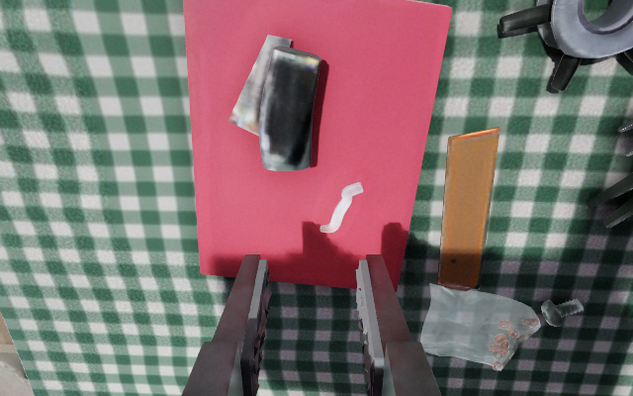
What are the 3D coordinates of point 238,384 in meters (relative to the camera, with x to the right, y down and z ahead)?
(-0.016, 0.038, 0.096)

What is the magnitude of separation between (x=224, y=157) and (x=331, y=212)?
0.160 ft

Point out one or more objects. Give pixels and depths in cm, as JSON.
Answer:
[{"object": "orange strip", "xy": [461, 267], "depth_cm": 20.6}, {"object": "small black block", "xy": [282, 78], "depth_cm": 15.1}, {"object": "silver screw", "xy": [558, 313], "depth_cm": 20.5}, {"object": "small clear plastic bag", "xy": [477, 319], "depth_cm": 21.4}]

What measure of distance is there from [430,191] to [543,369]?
0.118m

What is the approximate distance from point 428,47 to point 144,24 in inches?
4.01

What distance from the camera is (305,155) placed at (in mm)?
166

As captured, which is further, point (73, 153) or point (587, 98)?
point (73, 153)

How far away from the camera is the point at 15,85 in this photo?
0.599ft

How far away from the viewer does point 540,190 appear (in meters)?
0.189

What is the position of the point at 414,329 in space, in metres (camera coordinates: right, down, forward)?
(0.048, 0.064, 0.226)

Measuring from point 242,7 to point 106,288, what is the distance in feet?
0.491

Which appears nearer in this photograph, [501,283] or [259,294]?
[259,294]

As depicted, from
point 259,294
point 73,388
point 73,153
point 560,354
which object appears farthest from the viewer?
point 73,388

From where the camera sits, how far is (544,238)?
199 millimetres

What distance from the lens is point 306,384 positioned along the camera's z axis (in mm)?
248

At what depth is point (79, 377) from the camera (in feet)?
0.842

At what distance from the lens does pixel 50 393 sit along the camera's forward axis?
26.4cm

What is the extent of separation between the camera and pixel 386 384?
9.5 cm
